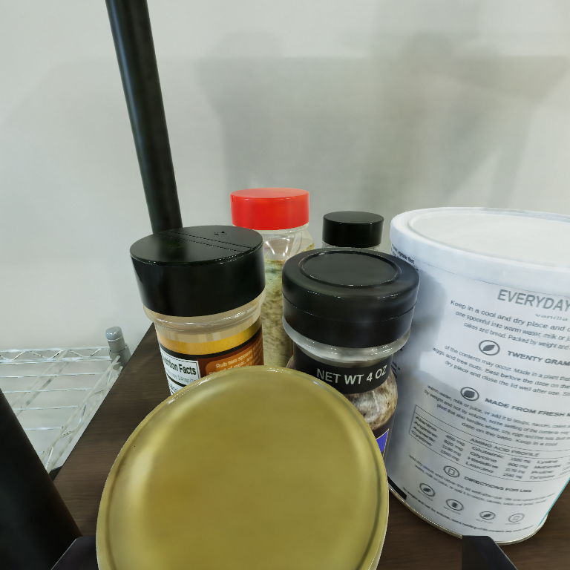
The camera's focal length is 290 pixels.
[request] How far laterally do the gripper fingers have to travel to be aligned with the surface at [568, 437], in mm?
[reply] 106 millimeters right
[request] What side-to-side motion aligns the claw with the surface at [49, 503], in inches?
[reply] 3 inches left
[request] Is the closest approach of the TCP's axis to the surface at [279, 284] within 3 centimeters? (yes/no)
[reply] no
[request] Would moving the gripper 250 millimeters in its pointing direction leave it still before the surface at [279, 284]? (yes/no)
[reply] no
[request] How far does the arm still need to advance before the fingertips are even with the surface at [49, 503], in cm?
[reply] 2 centimeters
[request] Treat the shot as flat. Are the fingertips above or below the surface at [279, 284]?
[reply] below
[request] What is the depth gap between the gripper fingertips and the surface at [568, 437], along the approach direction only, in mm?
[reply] 24 millimeters
